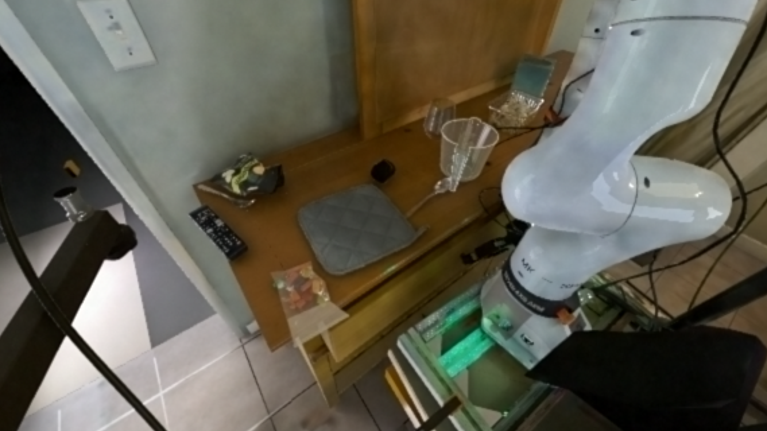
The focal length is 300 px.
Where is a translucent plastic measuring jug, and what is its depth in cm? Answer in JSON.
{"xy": [457, 151], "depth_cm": 68.6}
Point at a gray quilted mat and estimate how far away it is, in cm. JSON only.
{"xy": [340, 241], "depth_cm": 62.0}
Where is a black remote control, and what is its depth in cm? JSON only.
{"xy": [220, 233], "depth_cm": 60.7}
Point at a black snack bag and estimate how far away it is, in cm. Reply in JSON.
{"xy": [254, 177], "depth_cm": 67.5}
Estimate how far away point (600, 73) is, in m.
0.34
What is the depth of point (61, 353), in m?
1.25
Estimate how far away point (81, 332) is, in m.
1.31
